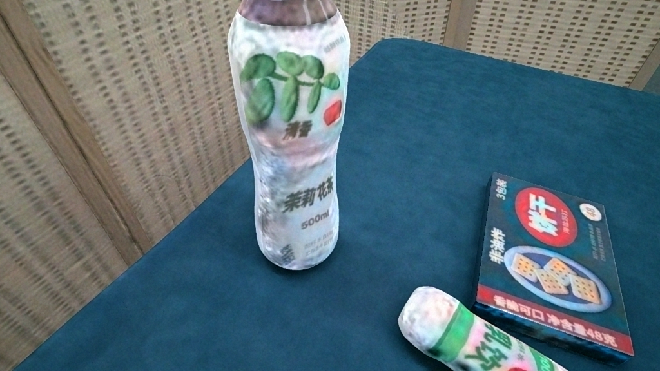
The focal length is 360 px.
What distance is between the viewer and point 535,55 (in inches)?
39.29

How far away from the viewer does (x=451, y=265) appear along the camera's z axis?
287mm

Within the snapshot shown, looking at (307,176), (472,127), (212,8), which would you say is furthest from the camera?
(212,8)

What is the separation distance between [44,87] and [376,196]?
1.648ft

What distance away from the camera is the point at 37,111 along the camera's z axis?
0.51 meters

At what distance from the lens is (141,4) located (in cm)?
56.7

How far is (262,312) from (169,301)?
0.07 meters

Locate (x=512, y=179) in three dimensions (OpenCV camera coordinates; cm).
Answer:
(17.1, -0.6, 33.6)

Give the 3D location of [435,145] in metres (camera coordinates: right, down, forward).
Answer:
(0.119, -0.045, 0.403)

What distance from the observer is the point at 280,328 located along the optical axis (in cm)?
24.6

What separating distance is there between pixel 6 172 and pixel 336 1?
712 mm

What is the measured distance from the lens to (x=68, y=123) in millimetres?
554

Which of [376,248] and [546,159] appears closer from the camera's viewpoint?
[376,248]

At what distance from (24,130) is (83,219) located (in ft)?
0.62

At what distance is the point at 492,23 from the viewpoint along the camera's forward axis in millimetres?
974

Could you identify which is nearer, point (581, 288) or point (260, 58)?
point (260, 58)

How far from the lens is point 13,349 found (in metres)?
0.60
